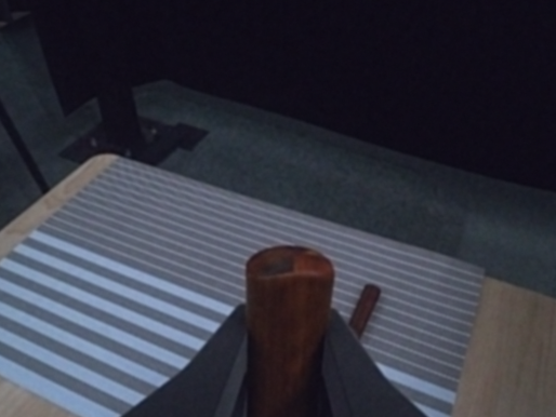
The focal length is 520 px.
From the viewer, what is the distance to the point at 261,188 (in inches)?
61.79

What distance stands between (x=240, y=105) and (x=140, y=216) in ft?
4.60

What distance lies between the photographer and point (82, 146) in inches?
67.08

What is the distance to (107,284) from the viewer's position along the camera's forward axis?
1.657ft

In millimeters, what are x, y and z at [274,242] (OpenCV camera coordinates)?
(-4, 37, 554)

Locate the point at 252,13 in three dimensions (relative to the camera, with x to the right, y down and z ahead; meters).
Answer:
(-0.068, -0.511, 1.404)

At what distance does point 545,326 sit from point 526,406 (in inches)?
3.64

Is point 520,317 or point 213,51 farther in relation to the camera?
point 213,51

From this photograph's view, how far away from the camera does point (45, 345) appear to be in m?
0.45

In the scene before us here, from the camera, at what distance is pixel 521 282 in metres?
1.31

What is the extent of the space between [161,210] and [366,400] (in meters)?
0.54

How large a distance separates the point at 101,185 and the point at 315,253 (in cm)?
56.8

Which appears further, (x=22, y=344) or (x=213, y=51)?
(x=213, y=51)

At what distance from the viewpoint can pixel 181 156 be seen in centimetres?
168.6

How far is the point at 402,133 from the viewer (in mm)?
1398

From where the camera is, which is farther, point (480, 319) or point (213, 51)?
point (213, 51)

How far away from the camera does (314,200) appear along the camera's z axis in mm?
1533

